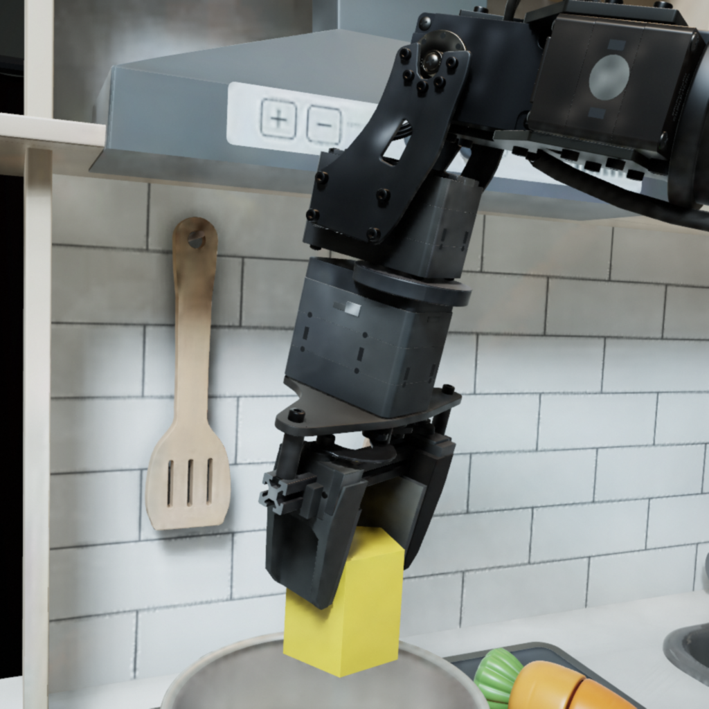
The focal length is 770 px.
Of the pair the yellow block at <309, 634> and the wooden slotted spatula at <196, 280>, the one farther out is the wooden slotted spatula.
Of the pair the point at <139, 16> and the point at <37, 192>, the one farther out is the point at <139, 16>.
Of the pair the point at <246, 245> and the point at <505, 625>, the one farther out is the point at <505, 625>.
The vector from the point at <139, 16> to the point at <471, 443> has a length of 30.0 centimetres.
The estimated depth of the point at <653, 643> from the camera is 47.6 centimetres.
